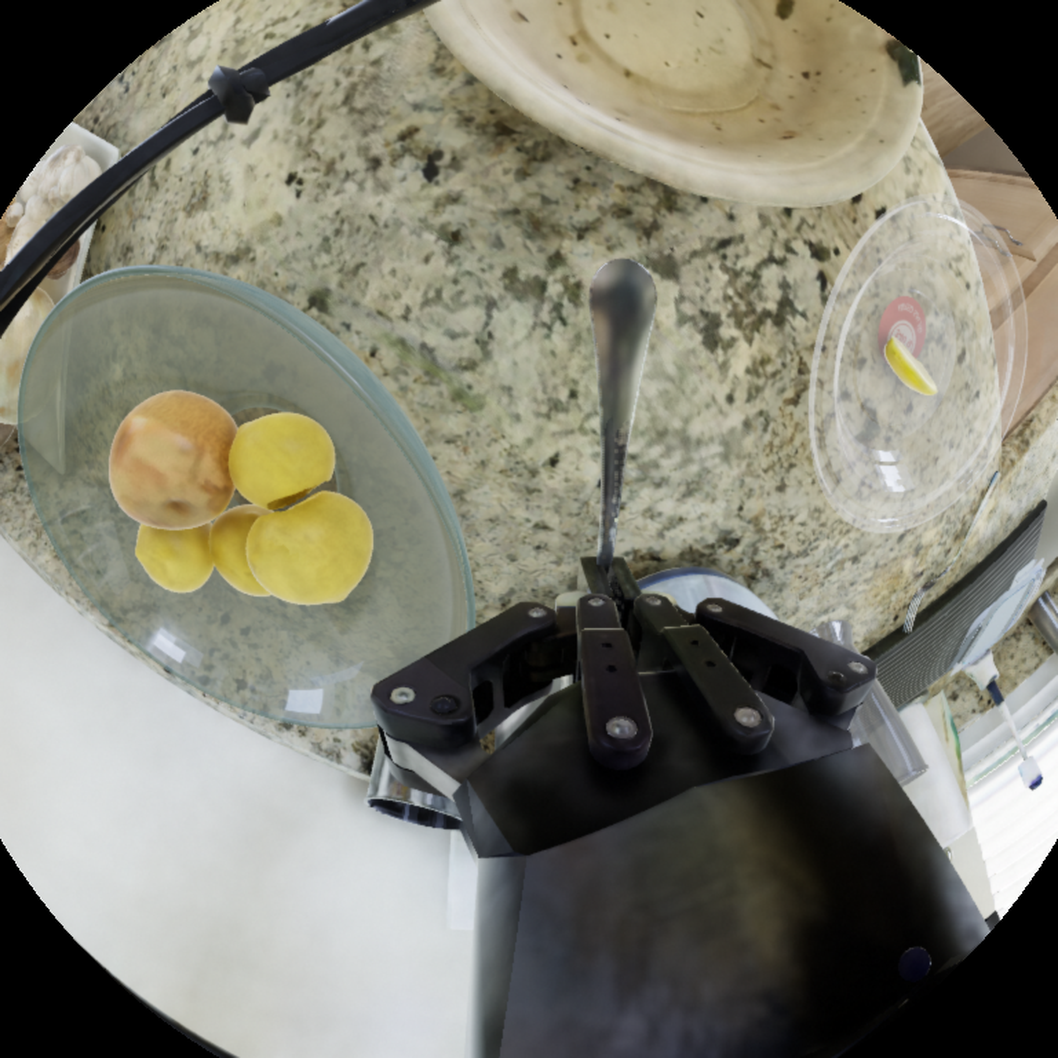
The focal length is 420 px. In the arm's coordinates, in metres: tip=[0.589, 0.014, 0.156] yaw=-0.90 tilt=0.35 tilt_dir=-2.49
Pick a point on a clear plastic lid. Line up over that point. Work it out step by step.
Clear plastic lid: at (944, 318)
Where the gripper would land: (577, 466)
Offset right in the picture ~ 0.251 m
Offset up in the picture ~ 0.136 m
Picture right, in the arm's axes = (cos(yaw), sin(yaw)) = (cos(-0.90), sin(-0.90)) = (0.622, -0.783)
Picture up, in the arm's axes = (-sin(yaw), cos(yaw)) = (0.783, 0.622)
Move = offset right * picture right + offset up * picture up = 0.251 * (0.622, -0.783) + 0.136 * (0.783, 0.622) = (0.263, -0.112) m
Goal = tip + move = (0.589, 0.014) + (0.263, -0.112) = (0.852, -0.098) m
Distance to move = sqrt(0.263**2 + (-0.112)**2) = 0.286 m
Lined up to begin with (within 0.02 m)? 0.286 >= 0.02, so no
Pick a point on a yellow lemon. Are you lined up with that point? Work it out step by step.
Yellow lemon: at (329, 543)
Where the gripper would land: (577, 466)
Offset right in the picture ~ -0.129 m
Offset up in the picture ~ -0.008 m
Picture right, in the arm's axes = (cos(yaw), sin(yaw)) = (cos(-0.90), sin(-0.90)) = (0.622, -0.783)
Picture up, in the arm's axes = (-sin(yaw), cos(yaw)) = (0.783, 0.622)
Move = offset right * picture right + offset up * picture up = -0.129 * (0.622, -0.783) + (-0.008) * (0.783, 0.622) = (-0.087, 0.096) m
Goal = tip + move = (0.589, 0.014) + (-0.087, 0.096) = (0.502, 0.110) m
Distance to move = sqrt((-0.087)**2 + 0.096**2) = 0.130 m
Lined up (within 0.02 m)? 0.130 >= 0.02, so no
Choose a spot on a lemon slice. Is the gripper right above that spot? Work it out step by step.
Lemon slice: at (919, 383)
Where the gripper would land: (577, 466)
Offset right in the picture ~ 0.213 m
Offset up in the picture ~ 0.088 m
Picture right, in the arm's axes = (cos(yaw), sin(yaw)) = (cos(-0.90), sin(-0.90)) = (0.622, -0.783)
Picture up, in the arm's axes = (-sin(yaw), cos(yaw)) = (0.783, 0.622)
Move = offset right * picture right + offset up * picture up = 0.213 * (0.622, -0.783) + 0.088 * (0.783, 0.622) = (0.201, -0.112) m
Goal = tip + move = (0.589, 0.014) + (0.201, -0.112) = (0.790, -0.098) m
Distance to move = sqrt(0.201**2 + (-0.112)**2) = 0.230 m
Lined up (within 0.02 m)? 0.230 >= 0.02, so no
